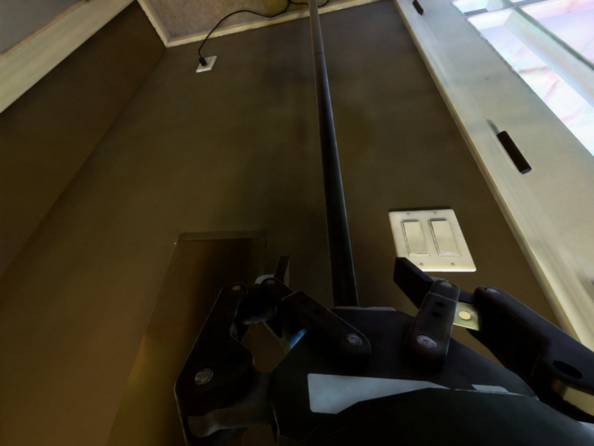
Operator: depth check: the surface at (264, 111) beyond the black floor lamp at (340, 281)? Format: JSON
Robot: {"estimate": true}
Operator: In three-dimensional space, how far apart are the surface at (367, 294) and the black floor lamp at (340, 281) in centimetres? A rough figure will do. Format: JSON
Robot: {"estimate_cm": 19}
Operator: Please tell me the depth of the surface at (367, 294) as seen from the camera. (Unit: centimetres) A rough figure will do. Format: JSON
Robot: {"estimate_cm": 31}
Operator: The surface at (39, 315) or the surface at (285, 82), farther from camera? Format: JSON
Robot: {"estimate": "surface at (285, 82)"}
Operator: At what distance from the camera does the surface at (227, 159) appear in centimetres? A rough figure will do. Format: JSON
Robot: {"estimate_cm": 52}
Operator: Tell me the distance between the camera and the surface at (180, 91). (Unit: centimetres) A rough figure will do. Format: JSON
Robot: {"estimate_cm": 75}
